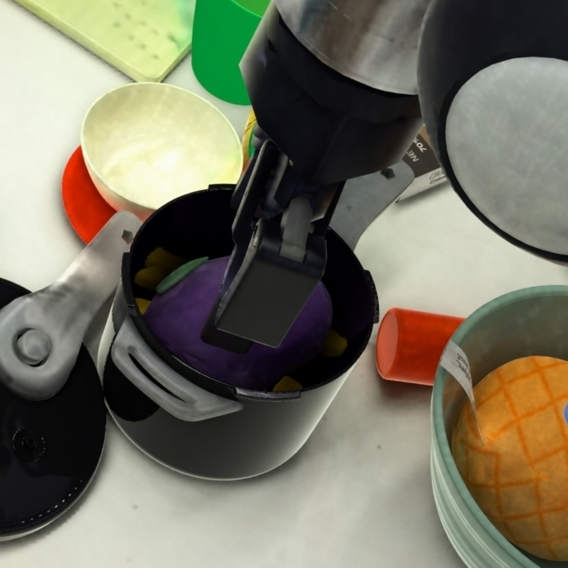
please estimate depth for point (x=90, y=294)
~78.2 centimetres
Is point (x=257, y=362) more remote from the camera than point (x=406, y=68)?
yes
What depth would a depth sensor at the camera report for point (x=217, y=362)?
~75.7 centimetres
